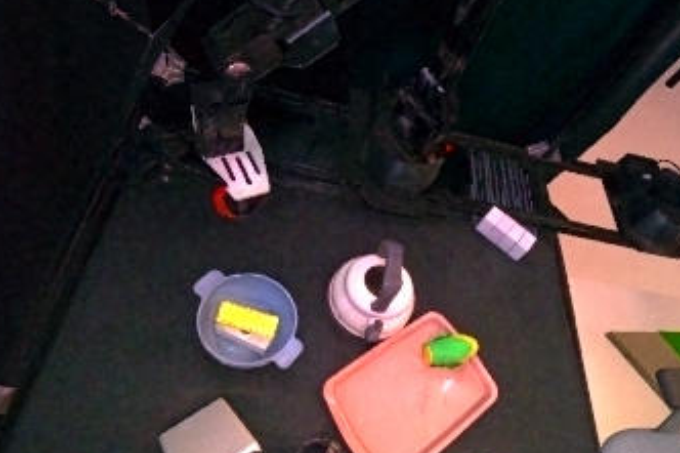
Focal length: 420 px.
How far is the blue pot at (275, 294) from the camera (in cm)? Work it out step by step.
True size ≈ 12.4 cm
Edges: (196, 319), (296, 319)
Apparent size = 296 - 196 = 100 px
Distance = focal length · true size / apparent size = 420 · 12.4 / 100 = 52.1 cm
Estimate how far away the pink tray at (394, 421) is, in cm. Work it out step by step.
True size ≈ 15.2 cm
Edges: (370, 349), (447, 444)
Apparent size = √((447 - 370)² + (444 - 349)²) = 122 px
Distance = focal length · true size / apparent size = 420 · 15.2 / 122 = 52.3 cm
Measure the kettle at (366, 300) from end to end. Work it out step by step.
True size ≈ 12.1 cm
Edges: (334, 320), (409, 275)
Apparent size = √((409 - 334)² + (320 - 275)²) = 87 px
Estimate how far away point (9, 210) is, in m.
0.42
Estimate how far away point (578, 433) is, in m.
0.60
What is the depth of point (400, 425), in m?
0.55
